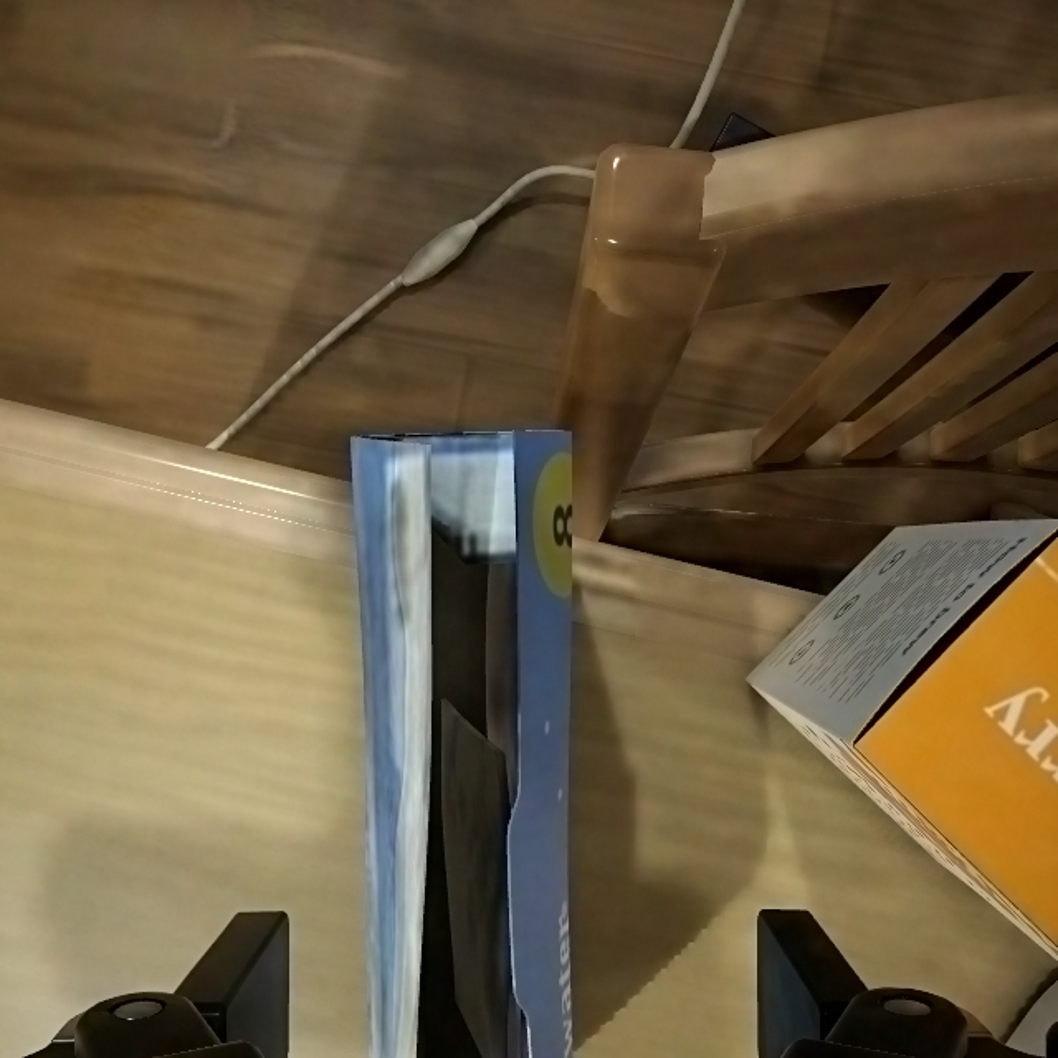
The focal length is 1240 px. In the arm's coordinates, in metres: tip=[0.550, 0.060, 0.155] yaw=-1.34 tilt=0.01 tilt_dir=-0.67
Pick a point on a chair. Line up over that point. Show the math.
Chair: pixel (724, 240)
Spot straight below the gripper: (522, 853)
Offset right in the image ≈ 0.049 m
Offset up in the image ≈ 0.134 m
Image right, in the arm's axes = (cos(yaw), sin(yaw)) = (cos(-1.34), sin(-1.34)) = (0.229, -0.973)
Image up, in the arm's axes = (-sin(yaw), cos(yaw)) = (0.973, 0.229)
Move = offset right × image right + offset up × image up = 0.049 × (0.229, -0.973) + 0.134 × (0.973, 0.229) = (0.142, -0.017) m
New position = tip + move = (0.550, 0.060) + (0.142, -0.017) = (0.692, 0.043) m
Distance to move = √(0.142² + (-0.017)²) = 0.143 m
Lined up before the move (within 0.02 m)? 0.143 ≥ 0.02, so no
